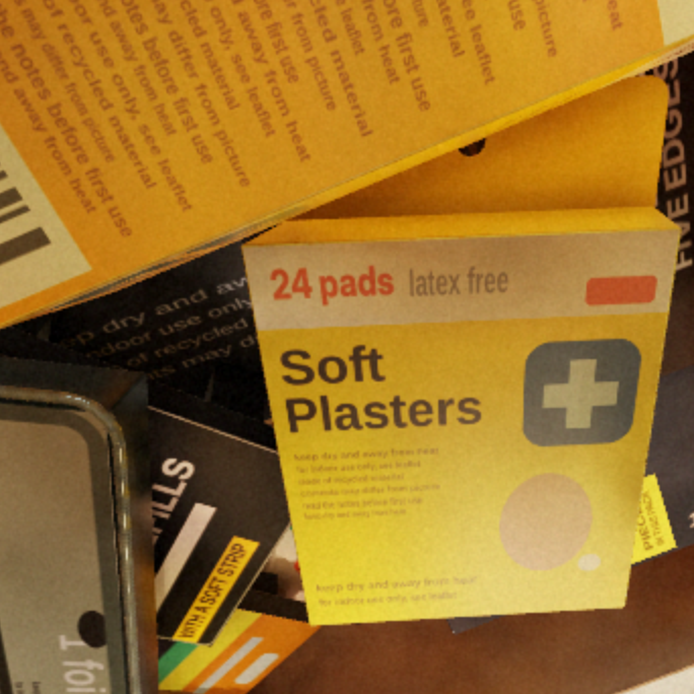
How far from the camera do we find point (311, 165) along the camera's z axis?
79mm

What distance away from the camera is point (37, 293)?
8.8 centimetres

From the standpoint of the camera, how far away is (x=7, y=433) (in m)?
0.10

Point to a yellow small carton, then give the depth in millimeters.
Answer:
(425, 293), 99 millimeters

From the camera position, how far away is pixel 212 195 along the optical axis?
82 mm

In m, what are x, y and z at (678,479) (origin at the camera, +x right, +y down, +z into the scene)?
(0.117, 0.047, 0.161)

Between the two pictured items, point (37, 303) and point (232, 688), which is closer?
point (37, 303)

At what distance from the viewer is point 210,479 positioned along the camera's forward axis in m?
0.14

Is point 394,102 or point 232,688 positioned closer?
point 394,102

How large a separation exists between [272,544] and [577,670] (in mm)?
151

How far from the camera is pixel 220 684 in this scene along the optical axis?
0.768 ft

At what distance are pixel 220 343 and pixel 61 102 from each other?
3.80 inches

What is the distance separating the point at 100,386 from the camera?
110mm

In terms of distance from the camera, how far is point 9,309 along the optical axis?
0.293ft

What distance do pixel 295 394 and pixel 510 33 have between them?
0.07 metres

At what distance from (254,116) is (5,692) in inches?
5.19

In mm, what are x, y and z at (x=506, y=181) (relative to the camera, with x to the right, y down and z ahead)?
(35, -34, 110)
